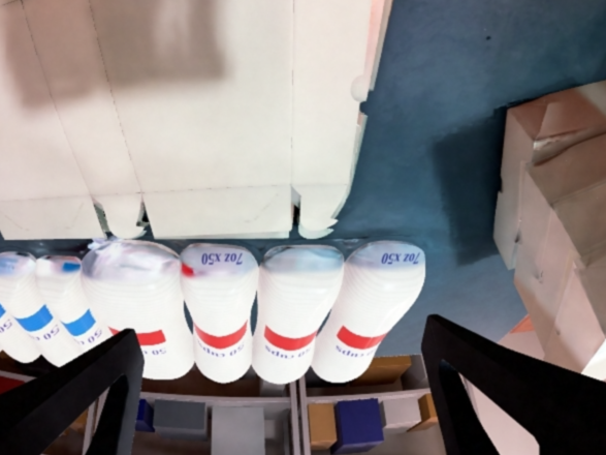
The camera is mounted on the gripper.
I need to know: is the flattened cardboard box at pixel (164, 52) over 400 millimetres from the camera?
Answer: no
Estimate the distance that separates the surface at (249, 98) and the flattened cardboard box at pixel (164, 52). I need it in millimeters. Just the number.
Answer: 70
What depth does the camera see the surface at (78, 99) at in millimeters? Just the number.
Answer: 249
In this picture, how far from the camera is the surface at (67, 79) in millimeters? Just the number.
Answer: 234
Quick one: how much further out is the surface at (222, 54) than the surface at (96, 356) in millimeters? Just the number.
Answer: 159
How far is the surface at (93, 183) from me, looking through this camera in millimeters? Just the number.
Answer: 311
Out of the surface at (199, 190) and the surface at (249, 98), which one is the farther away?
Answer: surface at (199, 190)
